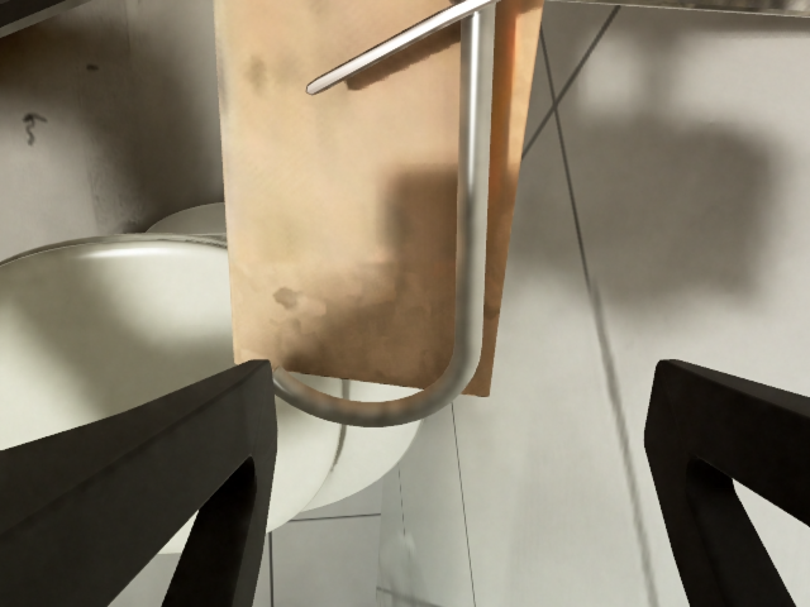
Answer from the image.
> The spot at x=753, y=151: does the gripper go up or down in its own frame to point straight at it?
Move the gripper down.
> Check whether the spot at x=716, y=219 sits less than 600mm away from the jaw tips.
Yes
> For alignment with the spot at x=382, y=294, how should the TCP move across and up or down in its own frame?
The gripper should go 14mm left and 18mm down.
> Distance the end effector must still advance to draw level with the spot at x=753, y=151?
That'd be 236mm.
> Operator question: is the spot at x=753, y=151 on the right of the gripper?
Yes
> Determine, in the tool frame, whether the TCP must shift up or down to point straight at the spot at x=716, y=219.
Go down.
